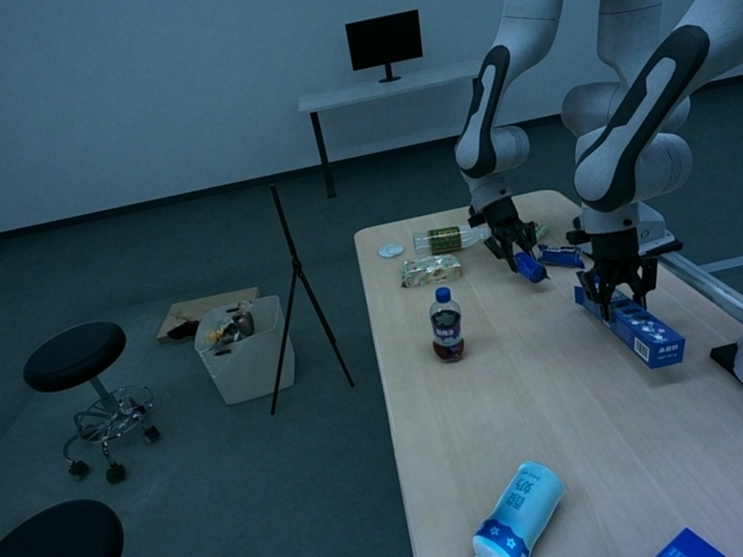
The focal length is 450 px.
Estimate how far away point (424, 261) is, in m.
1.194
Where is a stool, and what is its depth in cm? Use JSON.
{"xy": [47, 372], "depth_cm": 143.0}
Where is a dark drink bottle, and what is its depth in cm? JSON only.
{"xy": [450, 314], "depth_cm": 85.0}
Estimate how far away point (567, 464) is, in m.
0.683
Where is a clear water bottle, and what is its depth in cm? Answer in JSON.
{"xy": [430, 238], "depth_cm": 126.0}
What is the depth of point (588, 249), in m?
1.126
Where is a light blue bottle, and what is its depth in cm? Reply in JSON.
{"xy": [524, 527], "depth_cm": 56.3}
